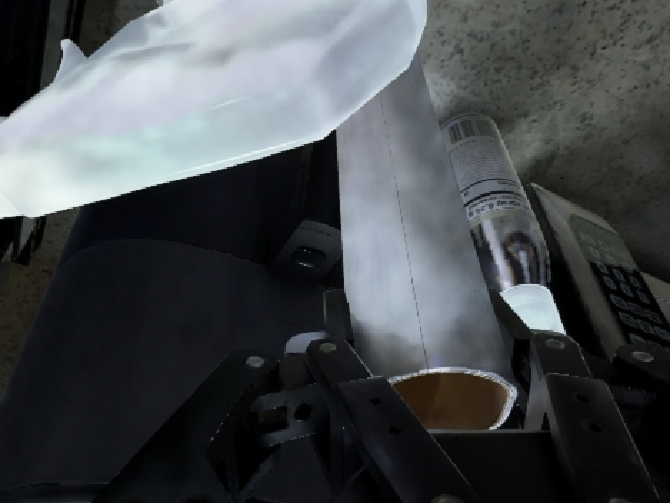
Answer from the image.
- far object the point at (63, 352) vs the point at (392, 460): the point at (63, 352)
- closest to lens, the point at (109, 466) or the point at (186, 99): the point at (186, 99)
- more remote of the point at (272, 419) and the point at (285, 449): the point at (285, 449)
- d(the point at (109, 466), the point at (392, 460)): 15.9 cm
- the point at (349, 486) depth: 8.5 cm
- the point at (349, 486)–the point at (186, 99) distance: 7.2 cm
